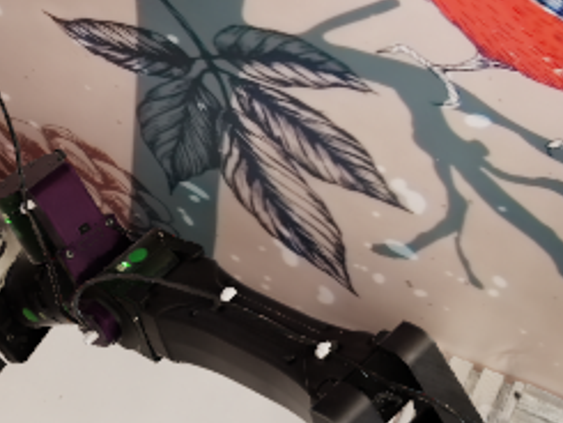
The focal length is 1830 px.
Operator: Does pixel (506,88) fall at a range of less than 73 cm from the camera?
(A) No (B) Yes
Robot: (A) No
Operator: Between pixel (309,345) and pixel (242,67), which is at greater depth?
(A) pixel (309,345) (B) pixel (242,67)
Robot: (B) pixel (242,67)
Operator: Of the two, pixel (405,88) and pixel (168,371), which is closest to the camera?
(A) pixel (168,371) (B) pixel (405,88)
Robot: (B) pixel (405,88)
